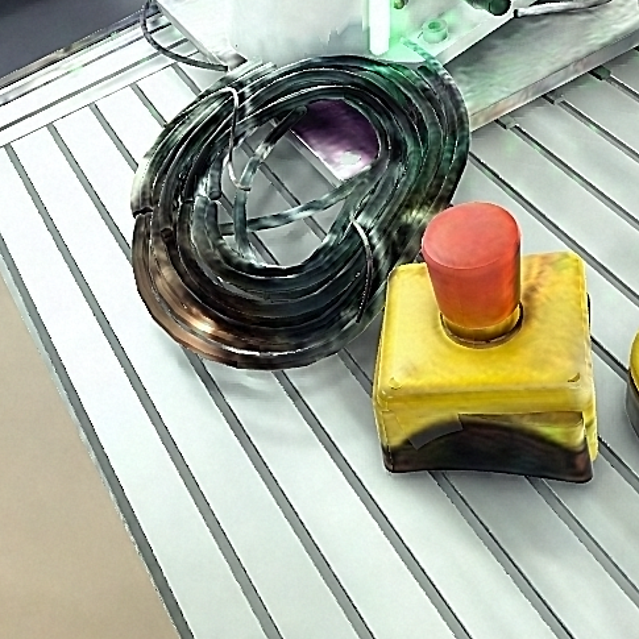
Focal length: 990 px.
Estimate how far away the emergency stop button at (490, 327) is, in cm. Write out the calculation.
Physical span ≈ 10.7 cm
Edges: (482, 471), (497, 205)
Span in the image = √((497 - 482)² + (471 - 205)²) = 266 px
Distance from the camera = focal length · physical span / span in the image = 990 · 10.7 / 266 = 39.8 cm
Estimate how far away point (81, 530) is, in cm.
26.5
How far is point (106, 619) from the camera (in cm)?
24.6
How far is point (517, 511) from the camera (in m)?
0.385
